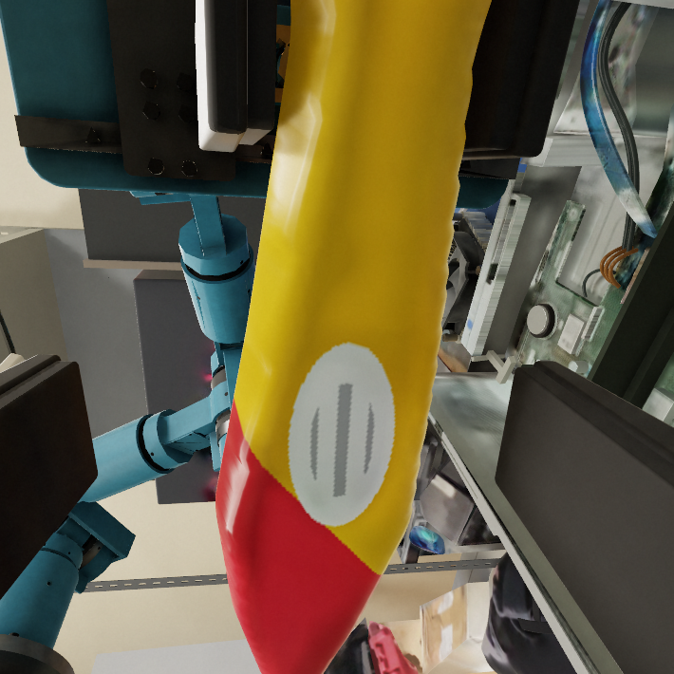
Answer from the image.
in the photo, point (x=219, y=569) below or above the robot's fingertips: below
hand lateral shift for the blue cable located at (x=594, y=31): 13 centimeters to the right
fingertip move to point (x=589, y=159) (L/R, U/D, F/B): 17 centimeters to the right; 6 centimeters up; 21 centimeters forward
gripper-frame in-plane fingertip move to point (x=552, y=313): 16 centimeters to the right; 3 centimeters down
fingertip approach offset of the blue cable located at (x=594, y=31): 16 centimeters
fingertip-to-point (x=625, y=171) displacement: 14 centimeters to the right; 5 centimeters up; 14 centimeters forward
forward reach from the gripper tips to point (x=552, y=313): 21 centimeters
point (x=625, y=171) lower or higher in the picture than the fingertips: higher
